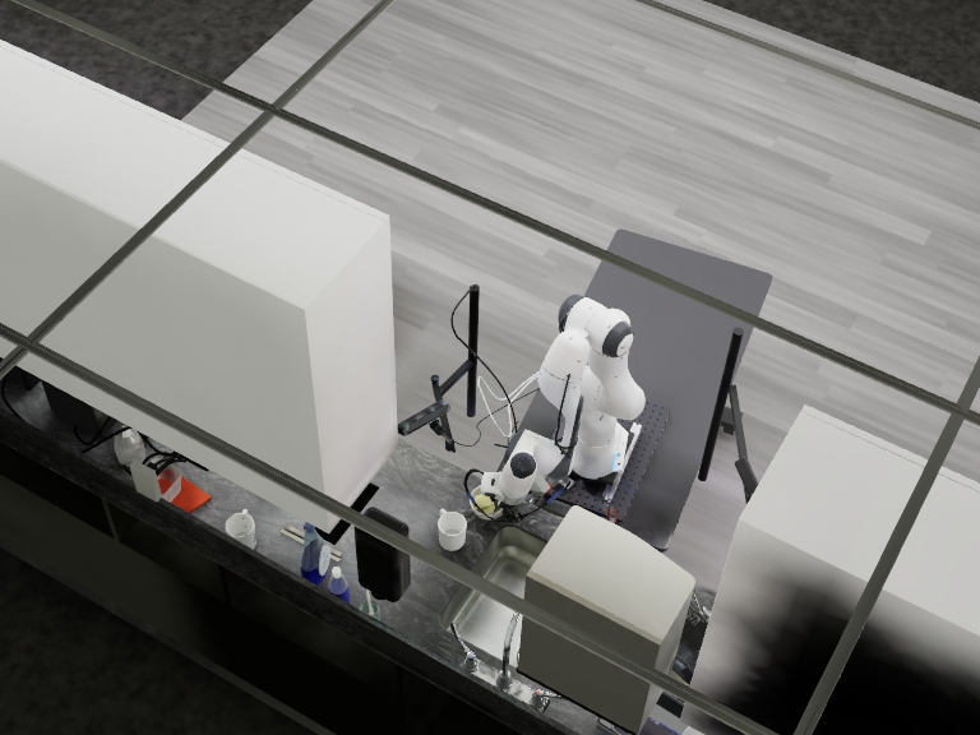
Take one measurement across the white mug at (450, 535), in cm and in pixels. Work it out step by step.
Real size ≈ 11.2 cm
Opposite edges: (449, 551), (453, 511)
Size in pixels = √((453 − 449)² + (551 − 511)²) = 40 px
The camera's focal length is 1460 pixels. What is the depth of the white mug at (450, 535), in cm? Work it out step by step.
Distance = focal length × real size ÷ size in pixels = 1460 × 11.2 ÷ 40 = 408.8 cm
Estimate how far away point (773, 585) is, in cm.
277.2
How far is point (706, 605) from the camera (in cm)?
406.3
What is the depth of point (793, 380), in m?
5.604
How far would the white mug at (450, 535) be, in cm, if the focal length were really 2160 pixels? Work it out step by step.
Distance = focal length × real size ÷ size in pixels = 2160 × 11.2 ÷ 40 = 604.8 cm
